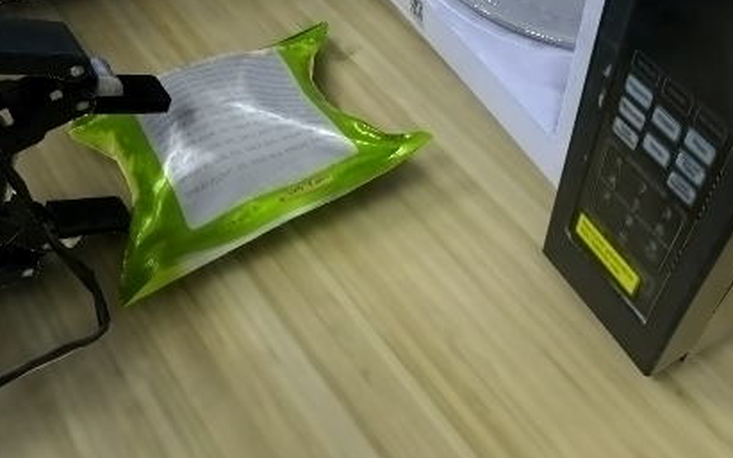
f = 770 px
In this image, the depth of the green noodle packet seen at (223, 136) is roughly forty centimetres.
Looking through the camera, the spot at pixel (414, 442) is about thirty-six centimetres away.
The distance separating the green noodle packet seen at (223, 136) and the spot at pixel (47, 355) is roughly fifteen centimetres.
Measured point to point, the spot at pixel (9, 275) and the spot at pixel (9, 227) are four centimetres apart.
